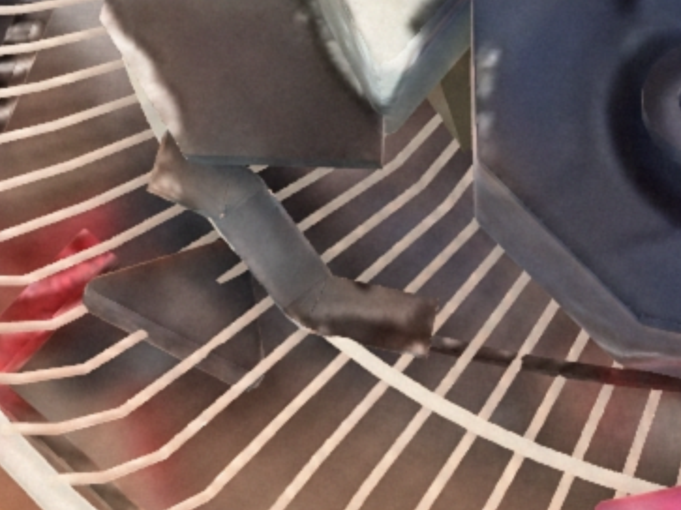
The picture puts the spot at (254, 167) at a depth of 219mm.
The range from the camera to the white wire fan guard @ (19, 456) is 176mm.
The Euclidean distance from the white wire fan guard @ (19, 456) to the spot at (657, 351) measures 79mm.
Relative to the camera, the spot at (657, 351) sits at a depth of 172mm.
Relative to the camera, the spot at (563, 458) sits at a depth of 185mm.
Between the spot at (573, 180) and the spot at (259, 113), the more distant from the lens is the spot at (259, 113).
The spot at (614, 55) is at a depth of 165mm.
